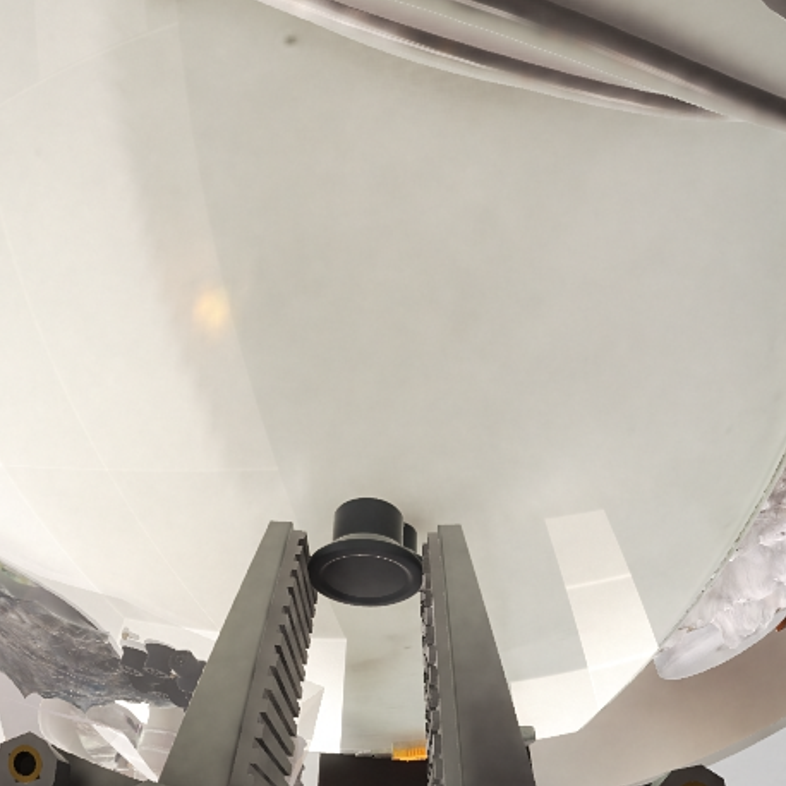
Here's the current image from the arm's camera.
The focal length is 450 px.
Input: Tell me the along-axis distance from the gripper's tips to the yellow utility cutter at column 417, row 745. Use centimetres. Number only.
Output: 8
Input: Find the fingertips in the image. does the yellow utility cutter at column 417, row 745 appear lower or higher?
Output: lower
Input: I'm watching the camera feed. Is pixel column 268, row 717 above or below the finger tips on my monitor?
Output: below
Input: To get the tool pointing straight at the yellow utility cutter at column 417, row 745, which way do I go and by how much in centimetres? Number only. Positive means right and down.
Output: [2, 35]
